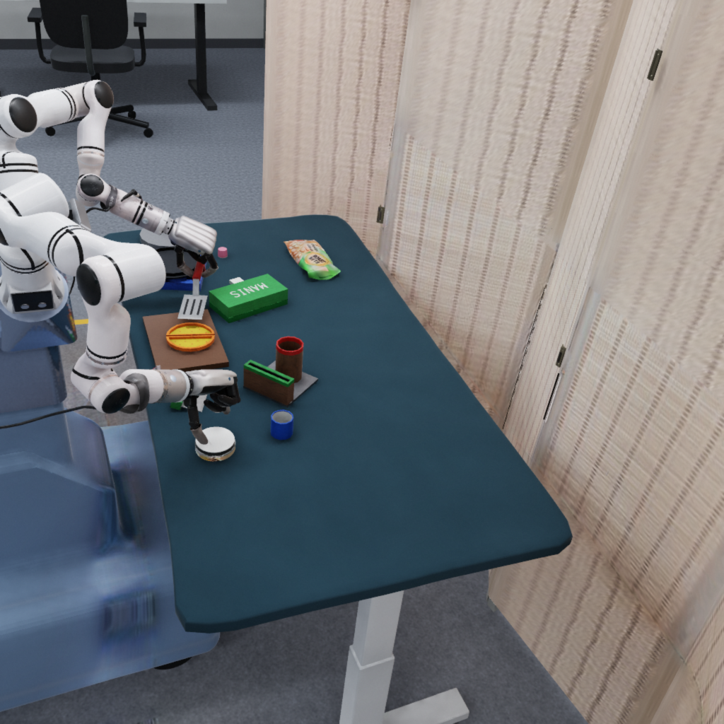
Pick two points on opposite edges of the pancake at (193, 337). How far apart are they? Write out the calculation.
Actual size ≈ 10.8 cm
Opposite edges: (166, 337), (214, 337)
Size in the image = 214 - 166 = 48 px
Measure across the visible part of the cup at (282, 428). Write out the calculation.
Actual size ≈ 6.0 cm
Opposite edges: (282, 410), (282, 439)
Size in the image = 439 - 410 = 29 px
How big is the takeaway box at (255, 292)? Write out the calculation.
Actual size ≈ 18.8 cm
Opposite edges: (210, 307), (282, 284)
Size in the image = √((282 - 210)² + (307 - 284)²) = 76 px
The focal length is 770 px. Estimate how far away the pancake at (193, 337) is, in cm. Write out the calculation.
Depth = focal length × actual size / size in the image = 770 × 10.8 / 48 = 173.2 cm
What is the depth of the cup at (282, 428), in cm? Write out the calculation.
Depth = focal length × actual size / size in the image = 770 × 6.0 / 29 = 159.3 cm
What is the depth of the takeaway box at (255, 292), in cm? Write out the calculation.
Depth = focal length × actual size / size in the image = 770 × 18.8 / 76 = 190.5 cm
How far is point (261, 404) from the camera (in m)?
1.621
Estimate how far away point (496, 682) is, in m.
1.959
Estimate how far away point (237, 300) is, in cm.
186.6
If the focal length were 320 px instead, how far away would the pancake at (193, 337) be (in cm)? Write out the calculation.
Depth = focal length × actual size / size in the image = 320 × 10.8 / 48 = 72.0 cm
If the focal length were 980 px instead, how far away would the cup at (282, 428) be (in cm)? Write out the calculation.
Depth = focal length × actual size / size in the image = 980 × 6.0 / 29 = 202.8 cm
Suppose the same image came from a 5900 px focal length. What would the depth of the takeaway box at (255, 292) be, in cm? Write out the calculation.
Depth = focal length × actual size / size in the image = 5900 × 18.8 / 76 = 1459.5 cm
